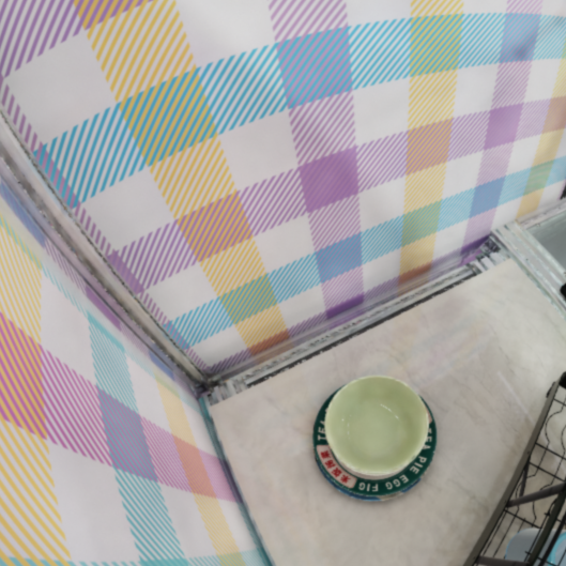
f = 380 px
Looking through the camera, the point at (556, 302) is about 65.8 cm away.
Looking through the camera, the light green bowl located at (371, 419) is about 58.0 cm away.
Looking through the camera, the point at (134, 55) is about 31.3 cm away.
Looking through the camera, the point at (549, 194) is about 78.8 cm away.
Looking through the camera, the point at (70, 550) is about 17.5 cm away.
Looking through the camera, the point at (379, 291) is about 80.0 cm away.
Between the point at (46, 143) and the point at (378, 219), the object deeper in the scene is the point at (378, 219).
